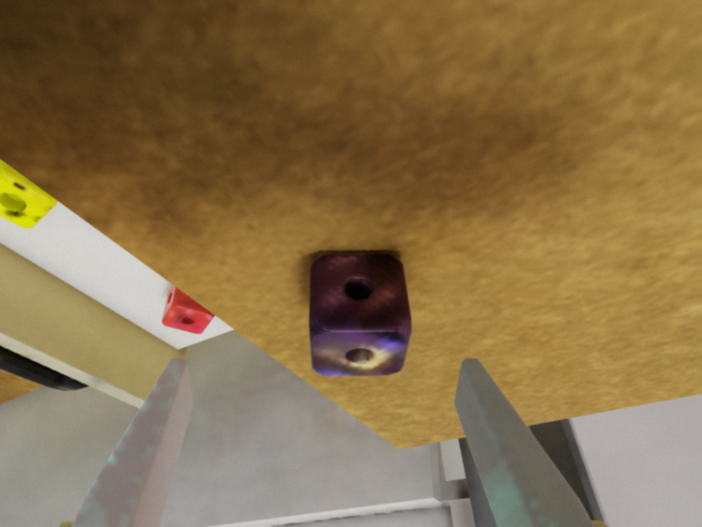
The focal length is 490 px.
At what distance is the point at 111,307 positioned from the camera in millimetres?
410

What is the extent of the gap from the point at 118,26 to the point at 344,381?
20.7 cm

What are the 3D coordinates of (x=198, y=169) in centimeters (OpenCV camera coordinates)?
(-5.0, -3.1, 15.7)

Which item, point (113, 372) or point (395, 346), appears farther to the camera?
point (113, 372)

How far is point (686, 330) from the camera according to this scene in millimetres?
246

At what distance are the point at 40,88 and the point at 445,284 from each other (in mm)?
160

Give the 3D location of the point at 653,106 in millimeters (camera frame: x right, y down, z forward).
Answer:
(86, -45, 150)

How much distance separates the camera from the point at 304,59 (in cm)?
13.1

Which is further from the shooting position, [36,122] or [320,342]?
[320,342]

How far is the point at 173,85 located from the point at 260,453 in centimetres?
40.5

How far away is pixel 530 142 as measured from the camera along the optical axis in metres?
0.16

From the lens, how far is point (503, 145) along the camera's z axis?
0.16 metres

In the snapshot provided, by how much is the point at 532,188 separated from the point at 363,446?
0.31 meters

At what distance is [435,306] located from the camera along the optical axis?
22.3cm

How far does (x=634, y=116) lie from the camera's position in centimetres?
15.2

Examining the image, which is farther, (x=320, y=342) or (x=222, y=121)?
(x=320, y=342)

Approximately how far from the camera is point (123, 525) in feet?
0.30
